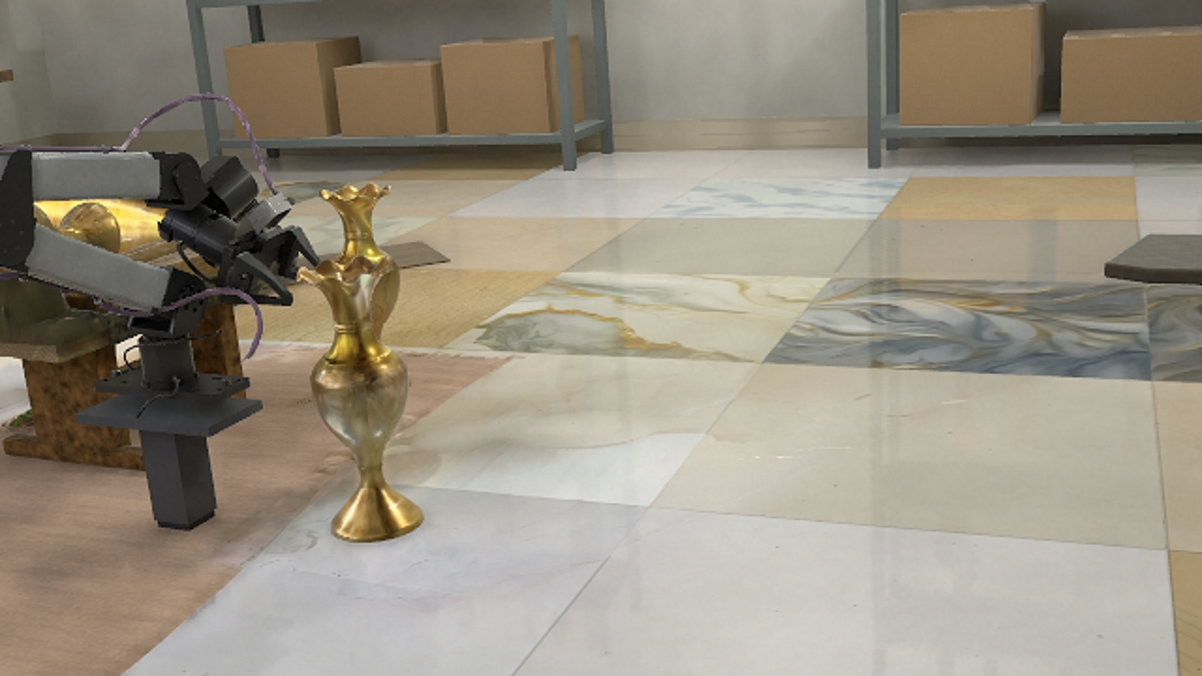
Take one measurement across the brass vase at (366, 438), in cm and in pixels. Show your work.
Actual size ≈ 33.9 cm
Edges: (344, 265), (380, 540)
Size in pixels = √((380 − 344)² + (540 − 265)²) = 277 px
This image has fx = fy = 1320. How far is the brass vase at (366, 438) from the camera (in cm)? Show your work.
Depth = focal length × actual size ÷ size in pixels = 1320 × 33.9 ÷ 277 = 161.5 cm
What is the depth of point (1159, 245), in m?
2.687
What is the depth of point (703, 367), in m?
2.198
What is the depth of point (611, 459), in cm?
182.1
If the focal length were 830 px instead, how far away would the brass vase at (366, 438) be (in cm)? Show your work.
Depth = focal length × actual size ÷ size in pixels = 830 × 33.9 ÷ 277 = 101.6 cm
